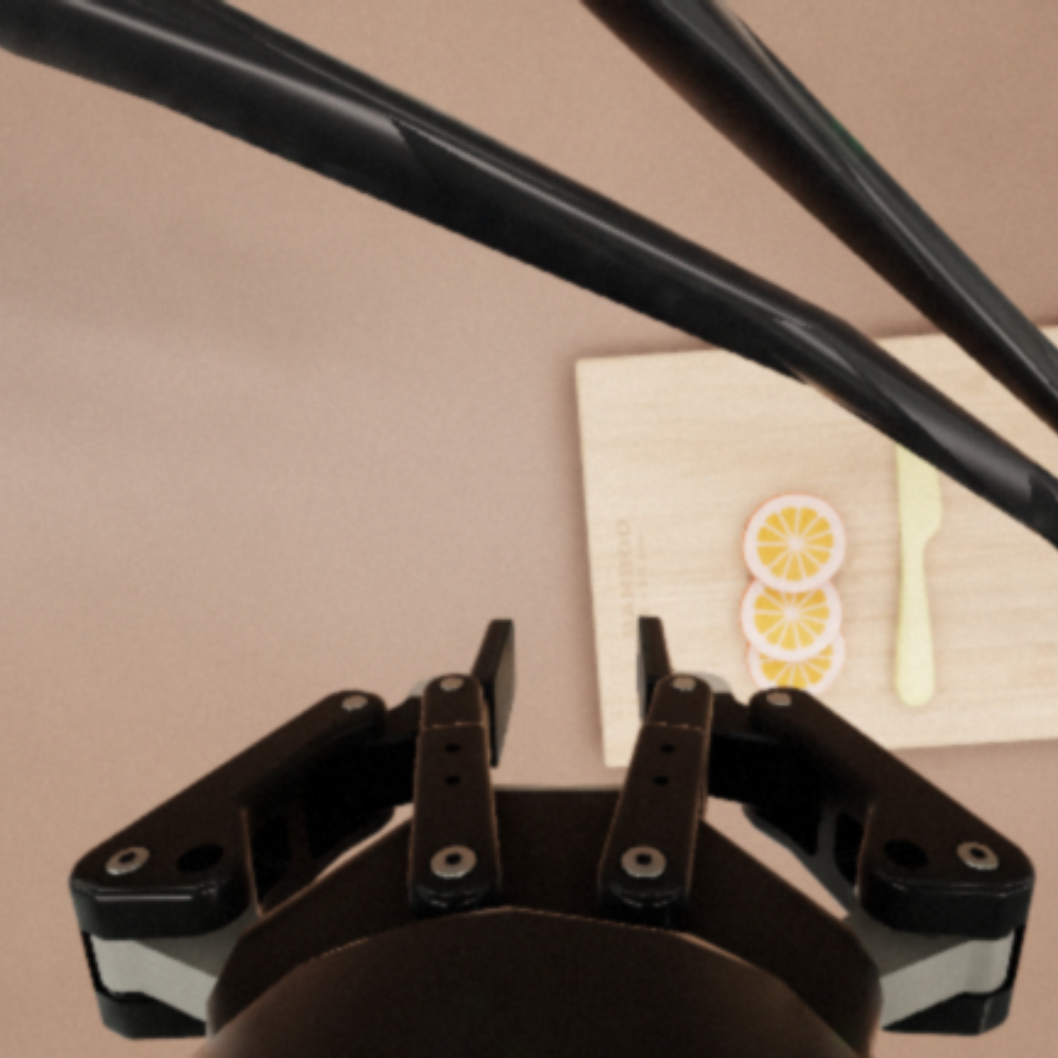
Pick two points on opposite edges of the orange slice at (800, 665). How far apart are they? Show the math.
Physical size ≈ 5.4 cm
Opposite edges: (749, 672), (844, 661)
Apparent size = sqrt((844 - 749)^2 + (672 - 661)^2) = 96 px
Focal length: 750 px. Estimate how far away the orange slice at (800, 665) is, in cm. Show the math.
Distance = focal length * physical size / apparent size = 750 * 5.4 / 96 = 42.2 cm
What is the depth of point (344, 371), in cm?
40.4
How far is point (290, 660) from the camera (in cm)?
44.5
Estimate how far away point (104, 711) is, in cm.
45.2
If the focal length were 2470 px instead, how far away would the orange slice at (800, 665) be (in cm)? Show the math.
Distance = focal length * physical size / apparent size = 2470 * 5.4 / 96 = 138.9 cm
